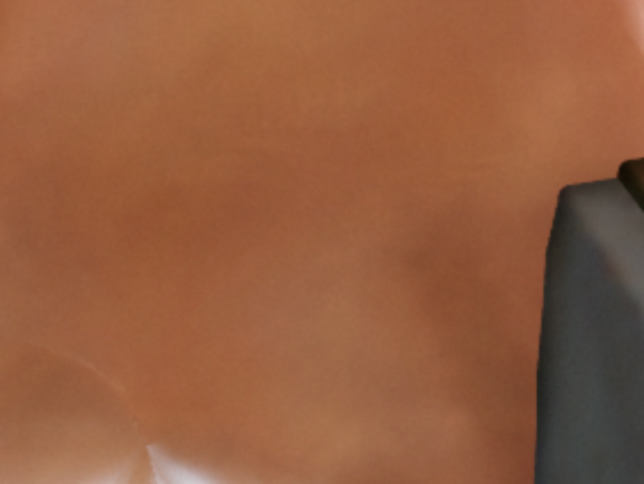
Depth of point (355,370) from the viewer? Write numbers in words.
Sixty-six millimetres.
I want to know how far point (521,412) is from the camera. Write numbers in words.
Sixty-eight millimetres.
Can you tell if point (546,366) is more than 94 millimetres away from the camera?
No.
How far off is point (503,154) from point (412,103)? Write numbers in words.
Five millimetres.
